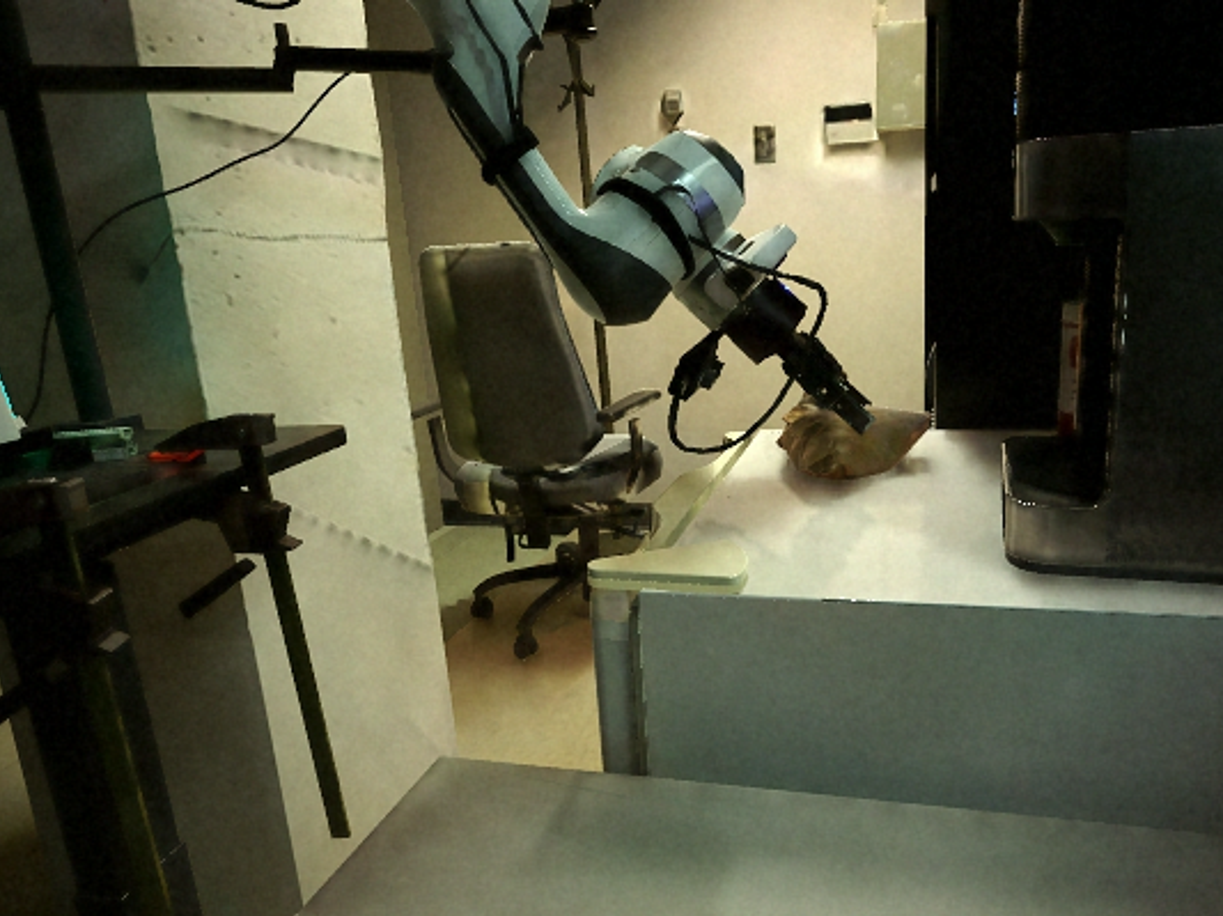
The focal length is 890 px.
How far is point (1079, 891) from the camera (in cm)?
48.9
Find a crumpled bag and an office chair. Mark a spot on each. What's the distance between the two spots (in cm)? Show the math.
Crumpled bag: at (813, 451), depth ~ 84.3 cm
Office chair: at (508, 363), depth ~ 201.0 cm
Difference across the image ~ 58.8 cm
Depth difference = 201.0 - 84.3 = 116.7 cm
Total distance = sqrt(difference across the image**2 + depth difference**2) = sqrt(58.8**2 + 116.7**2) = 130.7 cm
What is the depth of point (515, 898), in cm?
50.6
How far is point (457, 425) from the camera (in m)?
2.139
